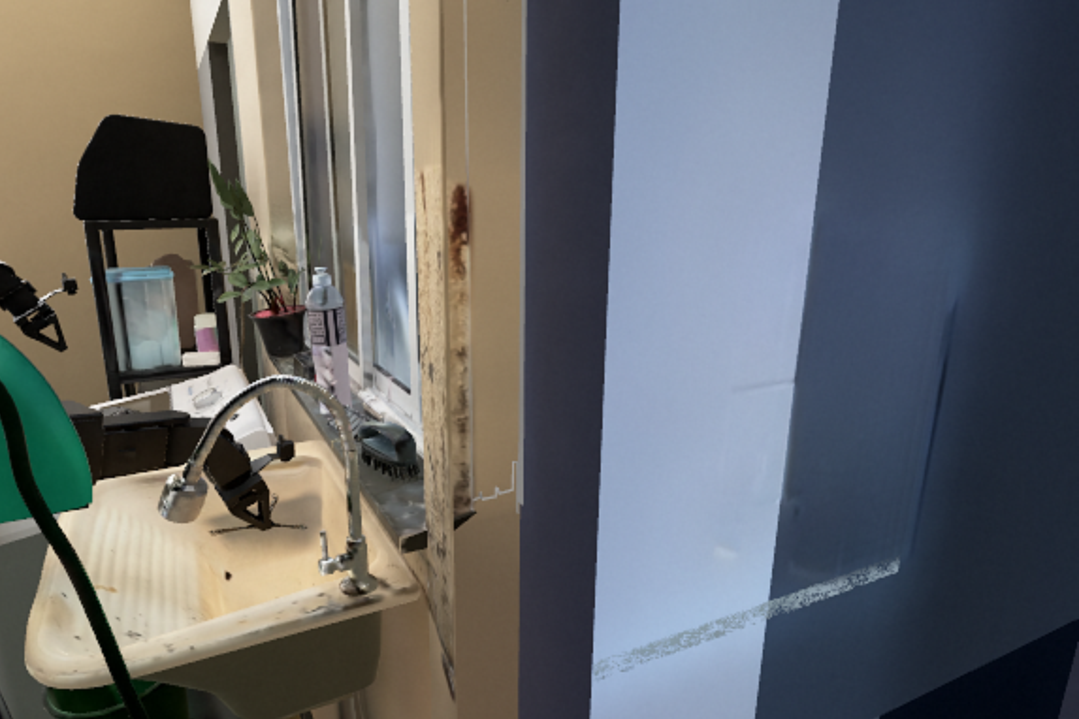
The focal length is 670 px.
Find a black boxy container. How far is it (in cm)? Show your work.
Location: (170, 159)
Edge pixels: (143, 119), (143, 220)
Size in pixels = 220 - 119 = 101 px
True size ≈ 24.7 cm
Distance = focal length * true size / size in pixels = 670 * 24.7 / 101 = 163.9 cm
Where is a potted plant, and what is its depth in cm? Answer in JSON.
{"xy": [277, 339], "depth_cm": 160.2}
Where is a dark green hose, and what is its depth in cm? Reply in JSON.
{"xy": [127, 693], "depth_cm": 68.1}
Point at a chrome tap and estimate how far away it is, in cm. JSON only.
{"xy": [354, 550], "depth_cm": 81.6}
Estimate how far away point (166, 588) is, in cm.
100.5
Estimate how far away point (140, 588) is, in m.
0.966
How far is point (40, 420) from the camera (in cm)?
64.1
